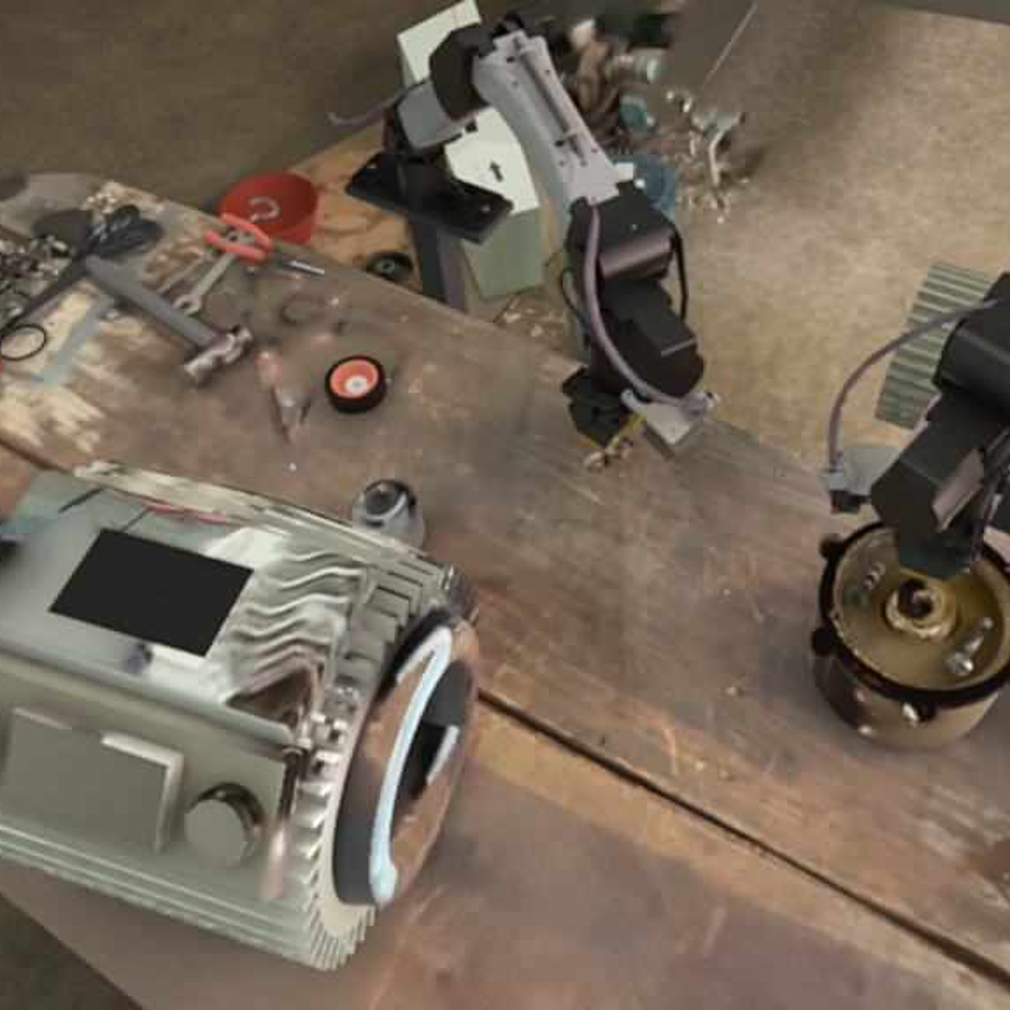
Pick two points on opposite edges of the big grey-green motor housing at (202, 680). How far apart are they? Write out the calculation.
Actual span: about 29.0 cm
Opposite edges: (125, 899), (268, 494)
Span in pixels = sqrt((268 - 125)^2 + (899 - 494)^2) = 430 px
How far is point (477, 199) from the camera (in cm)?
137.6
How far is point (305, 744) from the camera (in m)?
0.66
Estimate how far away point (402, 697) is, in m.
0.72
